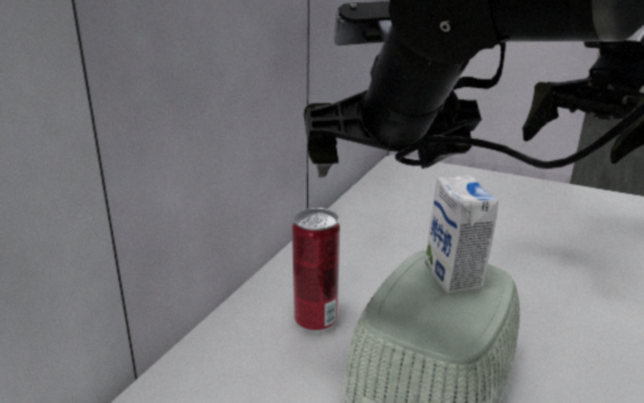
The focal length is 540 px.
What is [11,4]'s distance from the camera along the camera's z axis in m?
0.393

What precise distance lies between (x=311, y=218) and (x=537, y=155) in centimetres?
66.6

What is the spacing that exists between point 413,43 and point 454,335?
0.970 feet

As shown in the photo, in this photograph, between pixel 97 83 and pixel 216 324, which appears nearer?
pixel 97 83

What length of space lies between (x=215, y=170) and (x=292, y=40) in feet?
0.761

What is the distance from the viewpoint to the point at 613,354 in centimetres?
63.9

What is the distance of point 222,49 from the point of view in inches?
24.51

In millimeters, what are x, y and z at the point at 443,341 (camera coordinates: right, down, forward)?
(112, 129, 499)

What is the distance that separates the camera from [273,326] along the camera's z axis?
68.2 cm

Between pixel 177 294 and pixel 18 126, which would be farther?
pixel 177 294

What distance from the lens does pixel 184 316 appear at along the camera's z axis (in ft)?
2.158

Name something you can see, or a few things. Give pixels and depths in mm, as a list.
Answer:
- green basket [476, 325]: 521 mm
- red soda can [311, 312]: 655 mm

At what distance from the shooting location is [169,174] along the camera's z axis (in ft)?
1.911

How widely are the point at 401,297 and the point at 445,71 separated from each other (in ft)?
0.933

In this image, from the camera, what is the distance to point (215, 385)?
1.935 ft

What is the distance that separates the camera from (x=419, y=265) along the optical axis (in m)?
0.618

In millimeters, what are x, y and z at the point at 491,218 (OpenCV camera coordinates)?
(167, 17, 535)

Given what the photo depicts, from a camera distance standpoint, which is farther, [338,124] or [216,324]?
[216,324]
